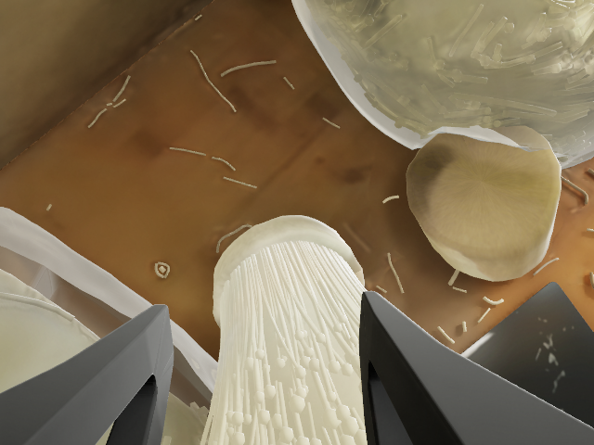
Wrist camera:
The round beige slice seen at <503, 229> lies at roughly 11.5 inches from the camera.
The spot at <296, 225> and the spot at <591, 237> differ in depth, and the closer of them is the spot at <296, 225>.
Of the two, the spot at <334, 283> and the spot at <395, 286>, the one nearest the camera is the spot at <334, 283>.
The distance from the camera to the spot at <556, 170> is 11.7 inches.
The spot at <195, 314> sits 12.3 inches from the camera.
From the viewpoint of this photo, the spot at <265, 186> is 13.4 inches away.
